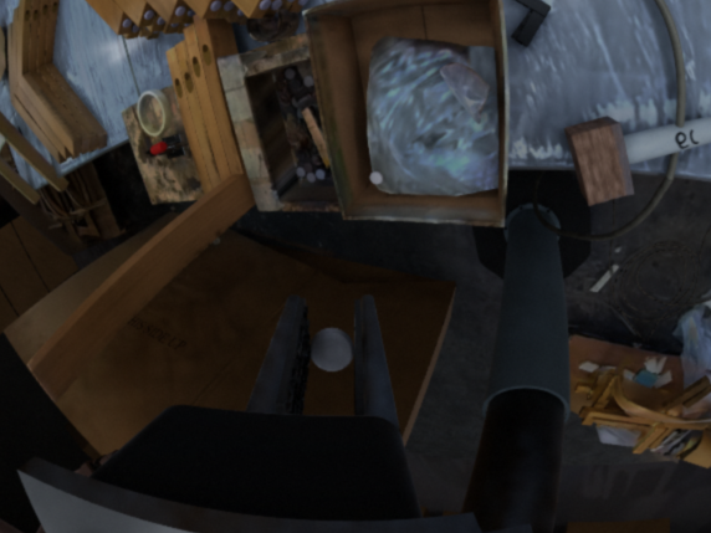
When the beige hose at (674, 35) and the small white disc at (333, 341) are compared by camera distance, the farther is the beige hose.
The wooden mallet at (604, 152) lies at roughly 31.4 centimeters from the camera.
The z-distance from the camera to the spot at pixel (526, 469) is 42.7 centimeters.
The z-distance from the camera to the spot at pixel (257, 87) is 43.1 centimeters.
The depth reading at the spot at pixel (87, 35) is 56.7 centimeters.
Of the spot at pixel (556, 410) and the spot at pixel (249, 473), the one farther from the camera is the spot at pixel (556, 410).
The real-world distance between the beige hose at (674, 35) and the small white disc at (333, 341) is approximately 45.6 centimeters.
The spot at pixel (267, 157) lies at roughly 46.9 centimeters from the camera.
